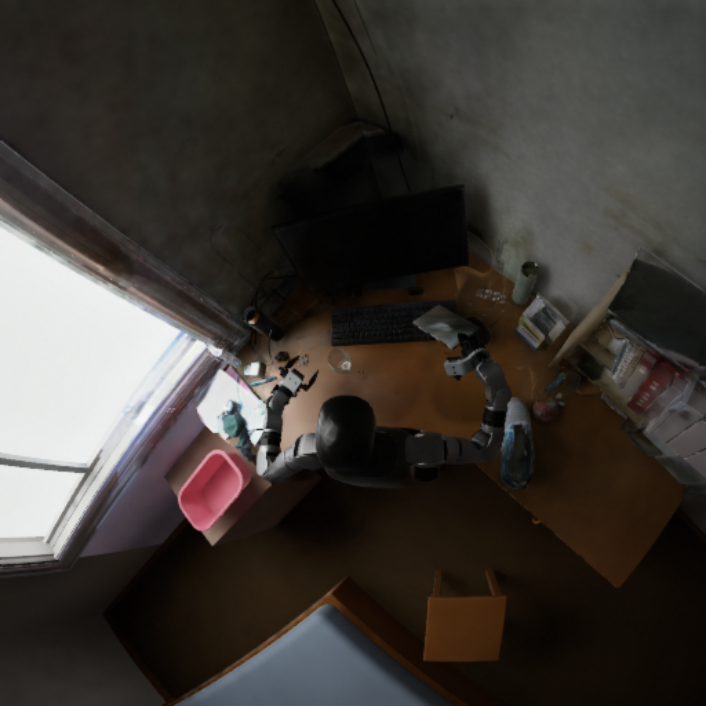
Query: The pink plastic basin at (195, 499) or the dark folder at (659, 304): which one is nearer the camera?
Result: the dark folder
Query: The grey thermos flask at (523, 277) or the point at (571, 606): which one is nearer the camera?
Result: the grey thermos flask at (523, 277)
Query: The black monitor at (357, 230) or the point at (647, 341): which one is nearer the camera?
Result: the point at (647, 341)
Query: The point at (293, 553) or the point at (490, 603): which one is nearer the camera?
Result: the point at (490, 603)
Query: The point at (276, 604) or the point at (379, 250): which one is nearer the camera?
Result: the point at (379, 250)
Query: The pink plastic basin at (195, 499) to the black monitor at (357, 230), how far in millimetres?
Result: 1224 millimeters
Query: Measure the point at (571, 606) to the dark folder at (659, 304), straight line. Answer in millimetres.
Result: 1721 millimeters
